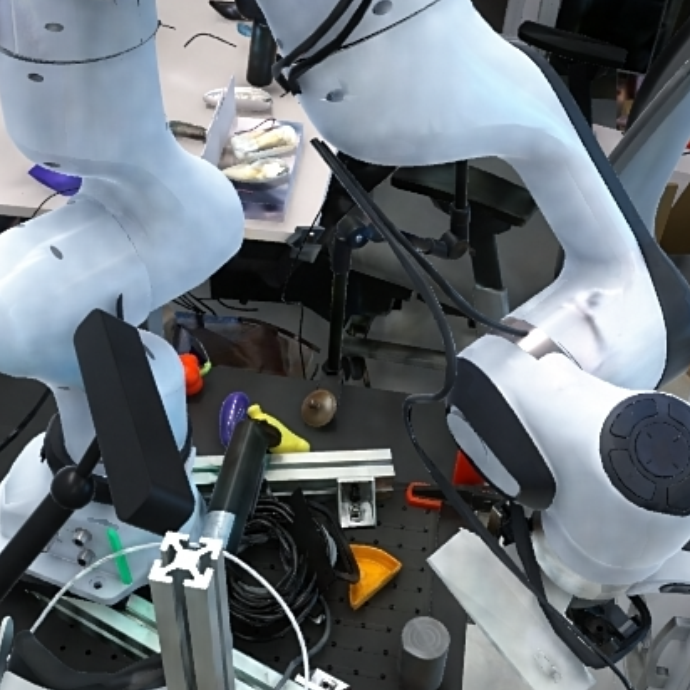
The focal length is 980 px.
Query: Point [556, 216] — depth, in inches?
Result: Depth: 24.9 inches.
Query: Tell me the distance from the viewpoint to the gray cylinder @ [417, 645]. In inches, please.
Result: I'd say 35.3 inches.
Query: Estimate how far from the lens the coiled black cable @ [307, 607] is. In inches, please.
Result: Looks like 37.4 inches.
Query: hey which is further back, point [119, 684] or the black cylinder @ [242, 479]
Result: That would be the black cylinder @ [242, 479].
Query: Please estimate how far the gray cylinder @ [417, 645] lies from the black cylinder @ [242, 479]. In inches, please.
Result: roughly 9.6 inches
Query: Which of point [605, 285] or point [447, 108] is the shorter distance from the camera?
Result: Looks like point [447, 108].
Query: Give me the direct distance from the coiled black cable @ [307, 607] to point [134, 543]. In inches, please.
Result: Estimated: 6.9 inches.
